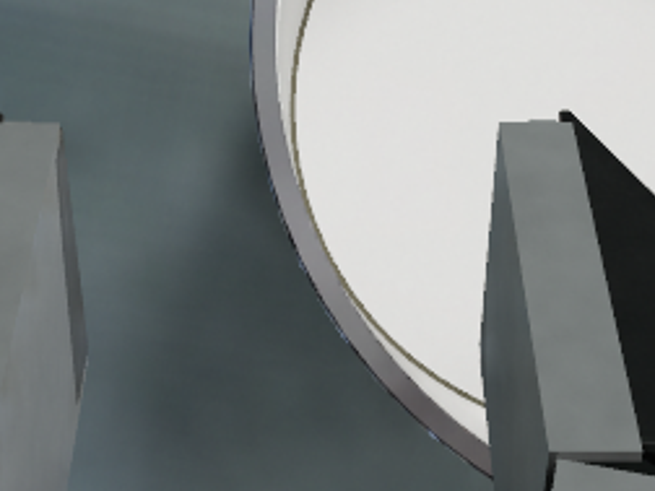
**Question:** Work out how far point (x=599, y=300) is from the camera's viewpoint. Use centimeters. Just the number.
**Answer:** 11.6

**Question:** Please compare point (x=344, y=255) and point (x=573, y=333) and say which is nearer to the camera.
**Answer:** point (x=573, y=333)

**Question:** What is the distance between point (x=391, y=131) and point (x=573, y=333), measured point to point (centimeters)? Just the number.
**Answer:** 13.3

**Question:** Q: distance between point (x=344, y=255) and point (x=479, y=24) (centimeters)? Just the number.
**Answer:** 4.1

**Question:** Which is at a greater distance from the camera, point (x=554, y=326) or point (x=479, y=24)?
**Answer:** point (x=479, y=24)

**Question:** Roughly how far is point (x=599, y=300) from point (x=632, y=76) in the actual scene (centimeters)? Just the number.
**Answer:** 13.5

**Question:** Is point (x=632, y=76) nearer than 10 centimetres to the camera or not? (Y/N)
**Answer:** N.

**Question:** Depth of point (x=391, y=131) from the viewer (centimeters)? Just the number.
**Answer:** 24.4

